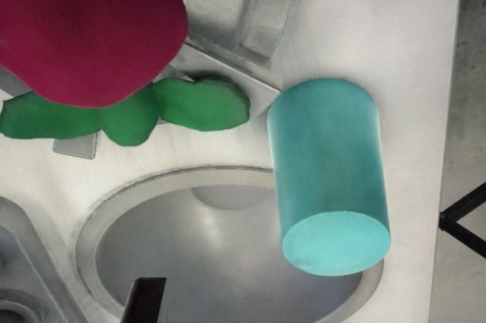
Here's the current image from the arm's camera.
Operator: Before approaching the magenta toy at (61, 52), how far must I move horizontally and vertically to be lined up (centimeters)?
Robot: Move the gripper 7.5 cm left and 5.2 cm up.
Operator: Give the horizontal offset in the image from the fingertips to the surface at (386, 188). Answer in centimeters.
Robot: Something like 4.4 cm right.
Operator: In the picture from the camera on the wrist, what's the up/down difference between the surface at (337, 119) and the gripper's direction line (centimeters)?
Robot: You need 1.8 cm up.
Operator: After a 21 cm push forward along its pointing axis, is the end effector still shy of the surface at (325, 183)?
Robot: nope
Operator: how far is the magenta toy in front of gripper along the direction its pointing
Answer in centimeters.
Robot: 4.0 cm.
Operator: Hey, is the hand aimed at the teal cup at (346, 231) to within about 1 cm?
Robot: nope
